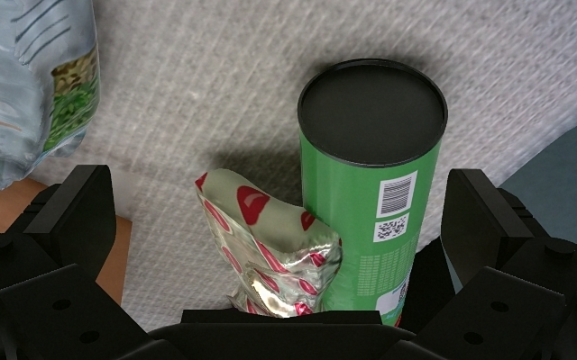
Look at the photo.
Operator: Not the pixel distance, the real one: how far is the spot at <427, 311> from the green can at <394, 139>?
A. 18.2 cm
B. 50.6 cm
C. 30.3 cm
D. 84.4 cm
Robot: B
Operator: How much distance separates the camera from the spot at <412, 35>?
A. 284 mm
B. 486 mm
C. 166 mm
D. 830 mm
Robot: A
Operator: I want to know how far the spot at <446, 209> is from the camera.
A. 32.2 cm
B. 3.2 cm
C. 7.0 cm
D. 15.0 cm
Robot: D
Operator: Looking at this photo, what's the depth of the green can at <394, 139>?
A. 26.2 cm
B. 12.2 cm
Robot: A
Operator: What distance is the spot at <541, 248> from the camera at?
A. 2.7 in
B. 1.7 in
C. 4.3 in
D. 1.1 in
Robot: C
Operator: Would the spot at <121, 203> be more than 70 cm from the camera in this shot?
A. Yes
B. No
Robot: B
